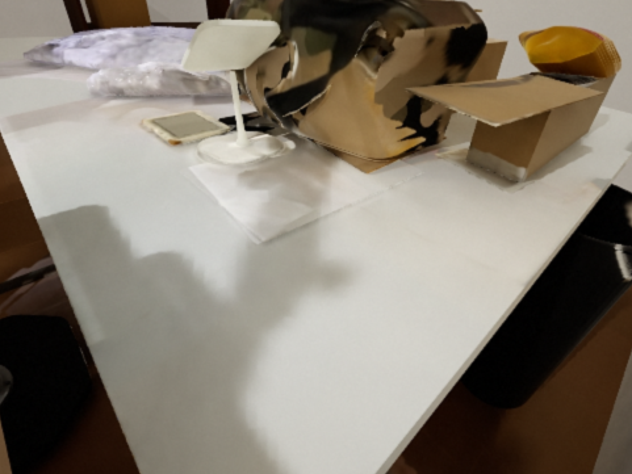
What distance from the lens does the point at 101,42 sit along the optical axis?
87.9cm

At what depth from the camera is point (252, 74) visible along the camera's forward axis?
0.561 meters

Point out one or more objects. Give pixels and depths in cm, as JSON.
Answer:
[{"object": "white paper sheet", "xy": [302, 194], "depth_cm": 46.1}, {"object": "white plastic bag", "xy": [129, 79], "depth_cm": 72.3}, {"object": "carton", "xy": [518, 149], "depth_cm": 49.2}, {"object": "yellow container", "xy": [541, 53], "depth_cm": 52.7}, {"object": "small framed tile", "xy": [170, 131], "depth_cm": 59.5}]

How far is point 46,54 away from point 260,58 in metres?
0.684

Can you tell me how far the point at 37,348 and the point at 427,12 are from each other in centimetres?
133.0

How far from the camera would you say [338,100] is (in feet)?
1.534

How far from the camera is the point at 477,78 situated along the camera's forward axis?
0.767m

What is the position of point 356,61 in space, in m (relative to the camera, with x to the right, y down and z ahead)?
(0.051, -0.220, 0.408)

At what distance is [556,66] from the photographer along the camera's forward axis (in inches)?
21.40

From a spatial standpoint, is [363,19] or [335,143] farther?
[335,143]

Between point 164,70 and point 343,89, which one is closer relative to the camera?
point 343,89

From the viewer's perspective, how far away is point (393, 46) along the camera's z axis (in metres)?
0.383

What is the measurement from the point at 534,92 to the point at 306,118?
338 mm

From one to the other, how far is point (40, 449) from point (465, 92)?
118.4 centimetres

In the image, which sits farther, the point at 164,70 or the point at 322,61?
the point at 164,70

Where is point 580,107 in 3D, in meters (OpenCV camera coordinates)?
(0.466, -0.230, 0.546)

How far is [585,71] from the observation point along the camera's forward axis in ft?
1.810

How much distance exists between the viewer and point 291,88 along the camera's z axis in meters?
0.516
